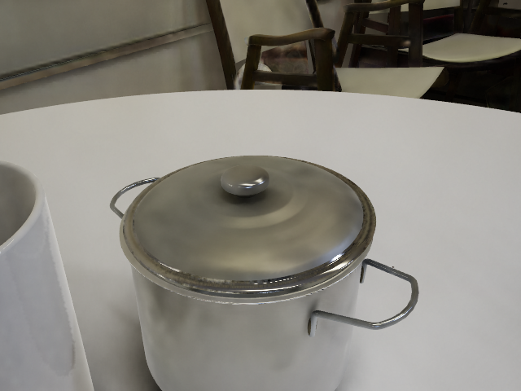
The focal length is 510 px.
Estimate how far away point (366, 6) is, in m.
1.574
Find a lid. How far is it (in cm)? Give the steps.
Location: (318, 213)
Endpoints: (123, 224), (375, 224)
Size in pixels = 375 - 123 = 252 px
Real size ≈ 9.2 cm
Distance from the camera = focal length × real size / size in pixels = 510 × 9.2 / 252 = 18.6 cm
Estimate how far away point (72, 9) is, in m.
1.261
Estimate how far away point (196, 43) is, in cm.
160.3
